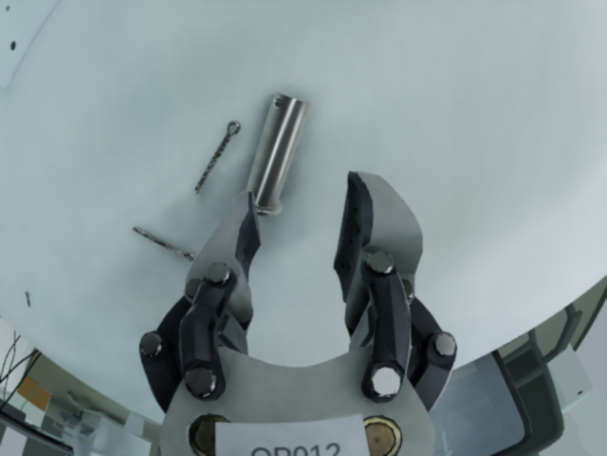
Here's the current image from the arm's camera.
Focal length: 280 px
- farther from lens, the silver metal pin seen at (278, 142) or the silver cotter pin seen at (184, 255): the silver cotter pin
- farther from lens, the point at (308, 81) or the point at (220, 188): the point at (220, 188)
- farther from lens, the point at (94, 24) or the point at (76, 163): the point at (76, 163)
